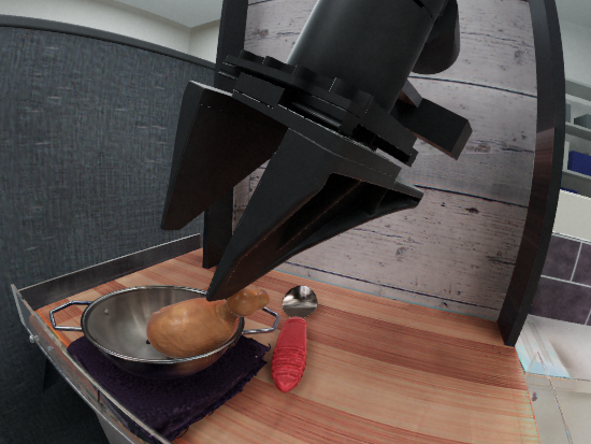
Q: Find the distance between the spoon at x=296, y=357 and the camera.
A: Its depth is about 0.181 m.
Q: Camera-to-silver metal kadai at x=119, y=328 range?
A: 0.170 m or so.
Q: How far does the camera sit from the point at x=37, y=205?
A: 0.236 m.
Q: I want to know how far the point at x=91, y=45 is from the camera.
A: It's 0.252 m away.
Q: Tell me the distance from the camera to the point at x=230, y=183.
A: Somewhere near 0.167 m.
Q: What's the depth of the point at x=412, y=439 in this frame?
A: The camera is 0.127 m from the point at x=412, y=439.
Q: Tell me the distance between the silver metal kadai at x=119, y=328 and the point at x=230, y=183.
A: roughly 0.124 m
